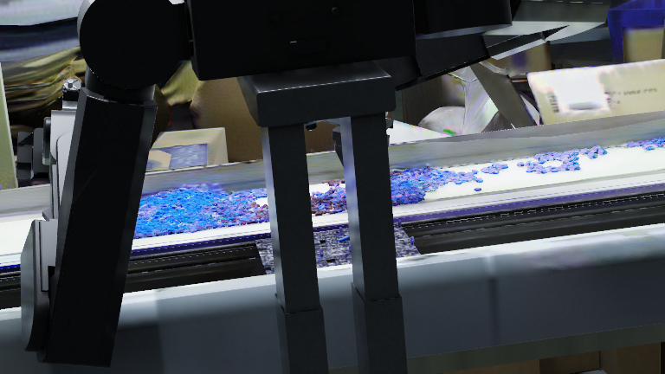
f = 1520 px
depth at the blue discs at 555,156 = 8.2 ft
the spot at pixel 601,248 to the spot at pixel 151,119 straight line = 2.2 ft
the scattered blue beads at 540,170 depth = 7.9 ft
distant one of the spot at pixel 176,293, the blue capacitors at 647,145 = the blue capacitors at 647,145
